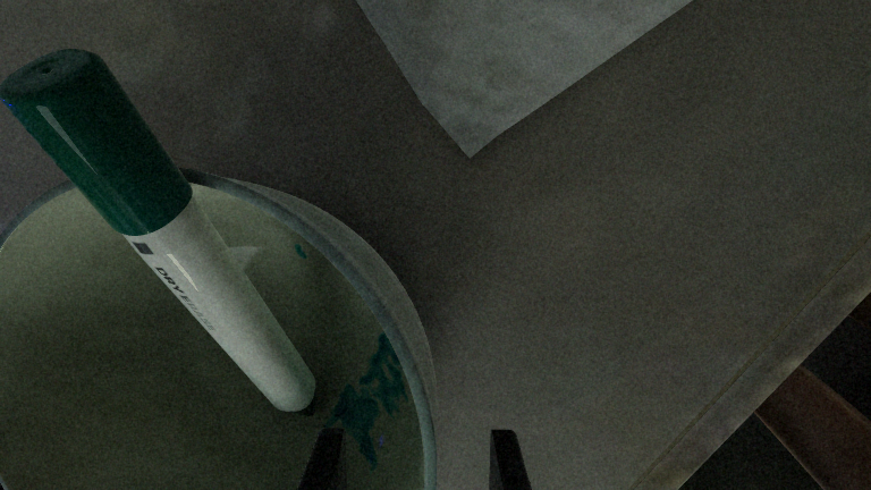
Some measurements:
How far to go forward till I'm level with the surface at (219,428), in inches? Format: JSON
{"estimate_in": 2.5}
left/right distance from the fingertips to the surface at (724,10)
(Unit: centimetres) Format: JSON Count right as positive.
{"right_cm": 9.4}
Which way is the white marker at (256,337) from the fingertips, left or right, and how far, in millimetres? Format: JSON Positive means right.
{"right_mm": -49}
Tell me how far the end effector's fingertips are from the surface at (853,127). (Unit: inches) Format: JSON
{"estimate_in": 6.5}
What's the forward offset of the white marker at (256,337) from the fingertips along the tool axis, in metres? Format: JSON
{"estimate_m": 0.014}
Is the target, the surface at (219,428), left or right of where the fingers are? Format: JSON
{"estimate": "left"}
